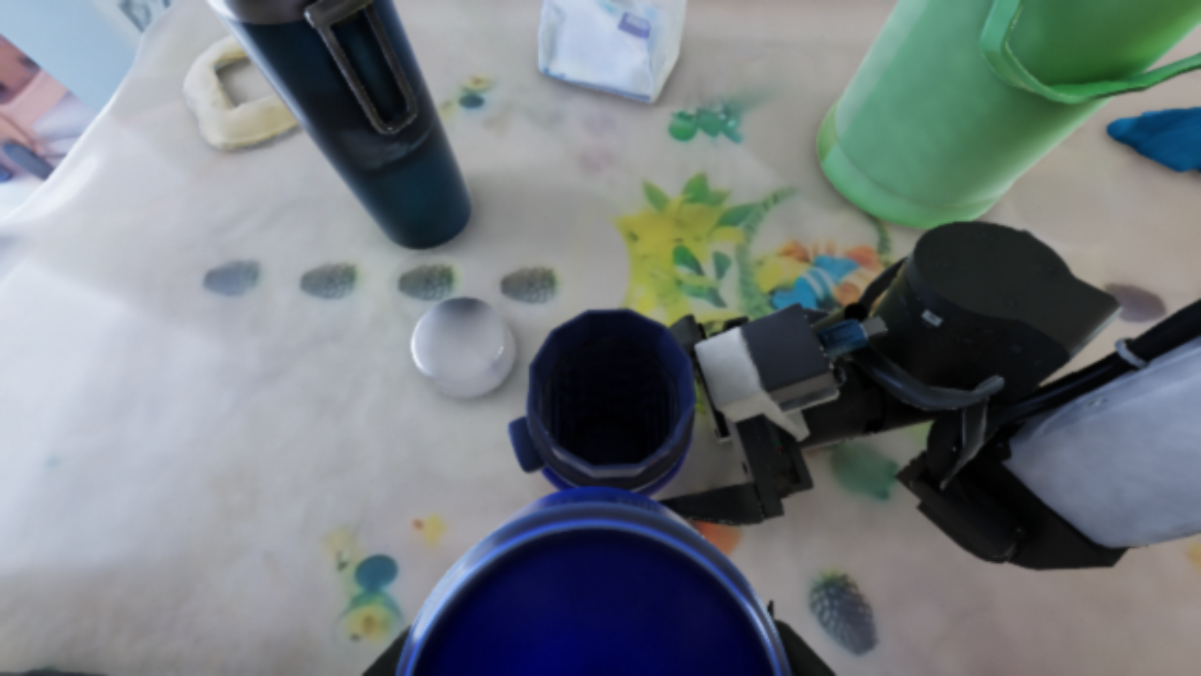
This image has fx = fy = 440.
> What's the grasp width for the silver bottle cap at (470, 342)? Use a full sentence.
A gripper closing on the silver bottle cap at (470, 342) needs an opening of about 7.5 centimetres.
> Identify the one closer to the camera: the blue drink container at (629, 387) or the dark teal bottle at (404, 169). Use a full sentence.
Looking at the blue drink container at (629, 387) and the dark teal bottle at (404, 169), the camera sits closer to the blue drink container.
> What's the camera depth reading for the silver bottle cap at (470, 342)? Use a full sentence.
The estimated depth of the silver bottle cap at (470, 342) from the camera is 31.3 centimetres.
